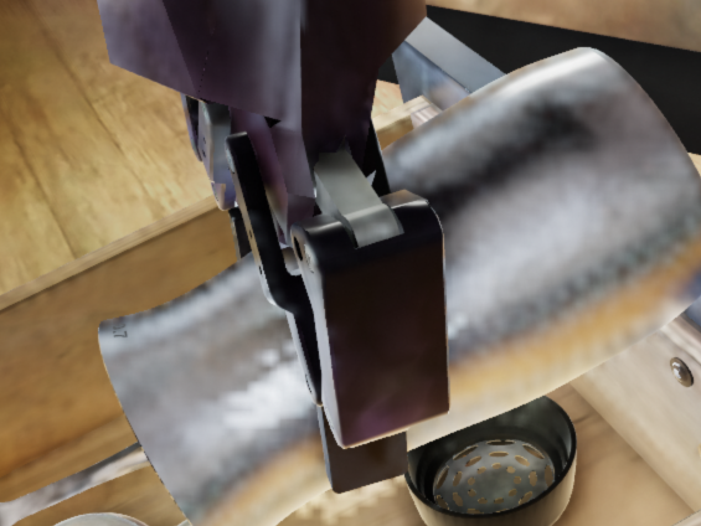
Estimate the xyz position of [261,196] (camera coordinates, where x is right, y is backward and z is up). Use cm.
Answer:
(-2.1, -28.0, 1.5)

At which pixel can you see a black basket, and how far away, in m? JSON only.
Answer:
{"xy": [555, 444], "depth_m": 0.485}

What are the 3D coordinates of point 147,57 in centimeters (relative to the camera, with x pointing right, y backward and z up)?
(-4.4, -25.8, 4.4)

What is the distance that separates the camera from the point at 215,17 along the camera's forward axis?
9.49 inches

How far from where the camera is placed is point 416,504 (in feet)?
1.543

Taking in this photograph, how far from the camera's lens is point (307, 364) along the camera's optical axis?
11.28 inches

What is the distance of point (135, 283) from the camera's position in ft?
1.734

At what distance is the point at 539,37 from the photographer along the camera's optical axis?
2.009ft

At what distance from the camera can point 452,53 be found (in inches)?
20.92

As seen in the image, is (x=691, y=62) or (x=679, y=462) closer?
(x=679, y=462)

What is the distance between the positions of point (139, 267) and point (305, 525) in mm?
133

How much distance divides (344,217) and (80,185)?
1.644 meters

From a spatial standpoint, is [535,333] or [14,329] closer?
[535,333]

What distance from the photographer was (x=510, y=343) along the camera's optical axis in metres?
0.313

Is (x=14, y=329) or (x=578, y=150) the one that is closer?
(x=578, y=150)

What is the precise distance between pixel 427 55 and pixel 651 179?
0.239 m

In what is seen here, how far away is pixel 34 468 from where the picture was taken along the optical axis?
551mm

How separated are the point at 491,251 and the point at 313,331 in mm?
53
